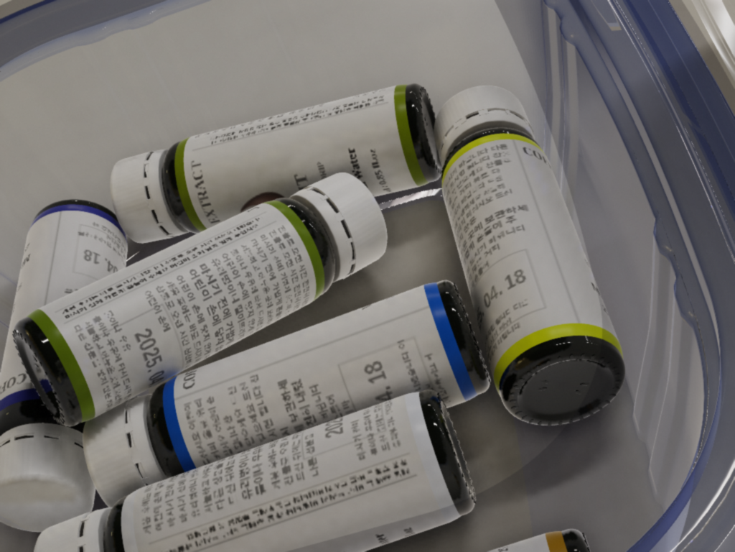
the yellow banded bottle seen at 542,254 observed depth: 21 centimetres
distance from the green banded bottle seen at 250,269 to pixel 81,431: 5 centimetres
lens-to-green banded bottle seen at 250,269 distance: 22 centimetres
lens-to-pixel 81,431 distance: 22 centimetres
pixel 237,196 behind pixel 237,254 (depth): 3 centimetres
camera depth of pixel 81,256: 25 centimetres
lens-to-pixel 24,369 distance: 23 centimetres
